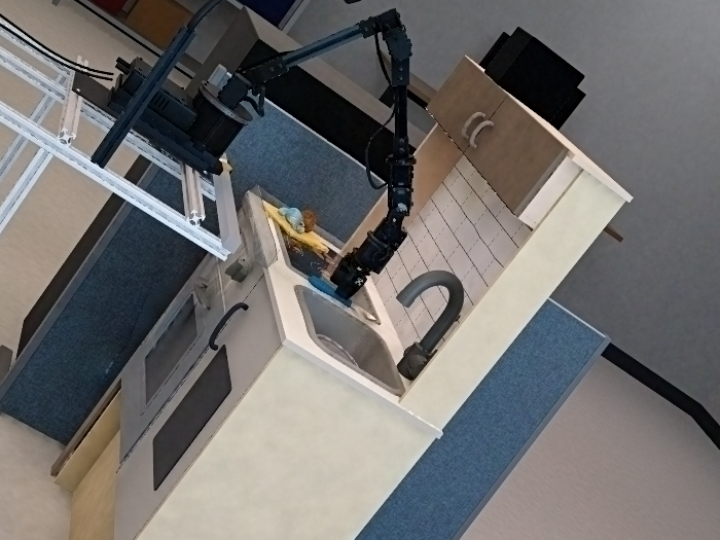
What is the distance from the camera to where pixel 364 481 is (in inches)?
73.91

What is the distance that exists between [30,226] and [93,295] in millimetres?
1103

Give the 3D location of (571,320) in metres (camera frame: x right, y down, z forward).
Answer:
(0.454, 0.108, 2.756)

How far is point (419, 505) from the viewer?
9.257ft

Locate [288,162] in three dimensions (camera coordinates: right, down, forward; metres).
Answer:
(-0.140, -0.212, 2.523)

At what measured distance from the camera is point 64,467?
8.088ft

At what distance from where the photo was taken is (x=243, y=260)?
2.105m

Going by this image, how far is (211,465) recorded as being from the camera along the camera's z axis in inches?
71.94

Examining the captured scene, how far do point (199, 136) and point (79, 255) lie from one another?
93.4 centimetres

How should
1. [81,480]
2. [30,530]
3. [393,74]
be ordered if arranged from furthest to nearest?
[81,480], [30,530], [393,74]

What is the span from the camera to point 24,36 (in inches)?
82.48

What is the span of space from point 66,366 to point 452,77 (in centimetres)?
96.0

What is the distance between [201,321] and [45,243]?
4.852 feet

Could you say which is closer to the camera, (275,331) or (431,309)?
(275,331)

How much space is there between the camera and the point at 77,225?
149.77 inches

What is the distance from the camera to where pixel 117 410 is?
2437 mm
